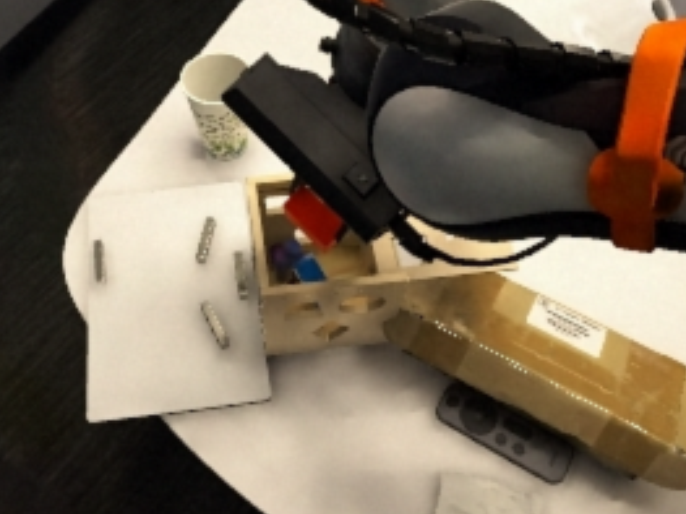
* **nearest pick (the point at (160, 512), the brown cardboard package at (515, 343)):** The brown cardboard package at (515, 343)
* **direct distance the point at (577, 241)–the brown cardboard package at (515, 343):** 22.8 centimeters
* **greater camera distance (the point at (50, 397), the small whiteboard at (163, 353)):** The point at (50, 397)
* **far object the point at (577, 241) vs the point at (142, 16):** The point at (142, 16)
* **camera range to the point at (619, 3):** 25.9 centimeters
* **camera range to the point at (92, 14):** 213.6 centimeters
